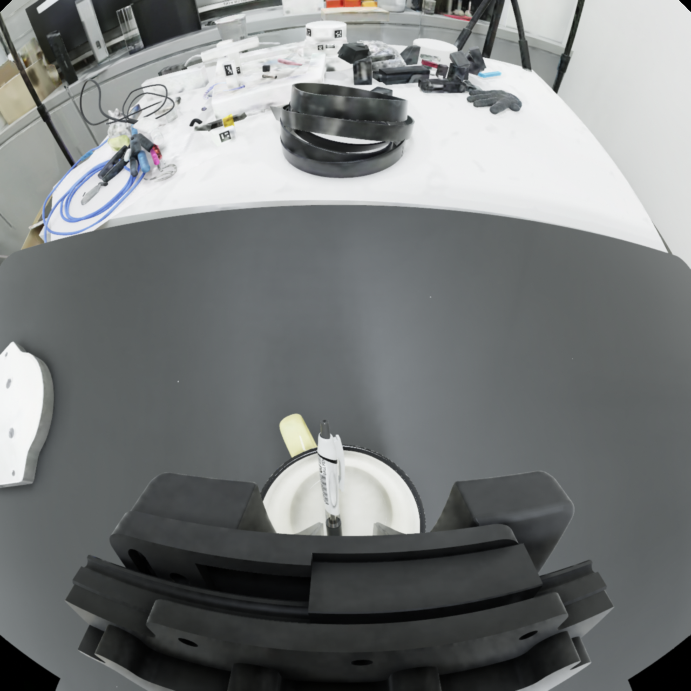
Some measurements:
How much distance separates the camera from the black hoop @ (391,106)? roughly 36.8 cm
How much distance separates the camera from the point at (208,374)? roughly 28.9 cm
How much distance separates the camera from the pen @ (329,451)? roughly 16.6 cm
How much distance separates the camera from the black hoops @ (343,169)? roughly 40.7 cm
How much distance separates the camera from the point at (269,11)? roughly 85.3 cm
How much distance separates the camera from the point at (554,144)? roughly 49.4 cm
